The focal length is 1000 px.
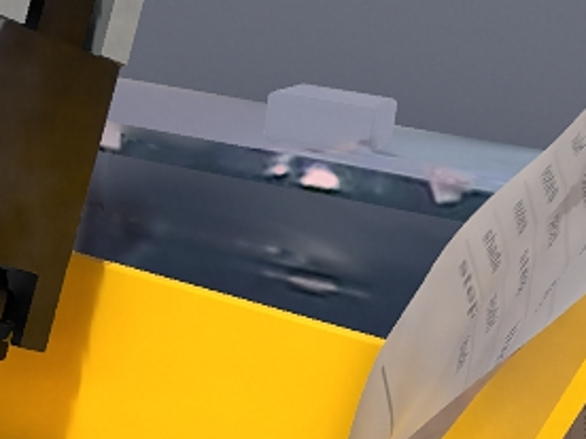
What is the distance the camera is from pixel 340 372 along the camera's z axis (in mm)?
285

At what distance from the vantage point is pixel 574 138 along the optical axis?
24.0 centimetres

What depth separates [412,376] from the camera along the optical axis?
24.9 cm

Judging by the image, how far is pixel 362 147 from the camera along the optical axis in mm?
1398

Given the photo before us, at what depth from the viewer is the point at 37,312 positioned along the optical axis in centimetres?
24.3

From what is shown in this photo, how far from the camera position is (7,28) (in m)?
0.24

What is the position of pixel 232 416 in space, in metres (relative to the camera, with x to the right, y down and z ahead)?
(-0.018, 0.058, 0.292)

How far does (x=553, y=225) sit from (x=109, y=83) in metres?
0.12

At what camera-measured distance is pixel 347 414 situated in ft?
0.93

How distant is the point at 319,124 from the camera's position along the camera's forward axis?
4.625ft

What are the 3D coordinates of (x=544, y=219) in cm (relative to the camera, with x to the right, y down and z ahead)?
(5.5, 0.0, 21.7)

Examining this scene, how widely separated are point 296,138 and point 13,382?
3.722 feet

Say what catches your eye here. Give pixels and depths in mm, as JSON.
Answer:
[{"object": "pale grey box", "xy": [325, 124], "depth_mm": 1407}]

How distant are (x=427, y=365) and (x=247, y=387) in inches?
2.66

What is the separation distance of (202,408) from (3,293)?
0.08 m
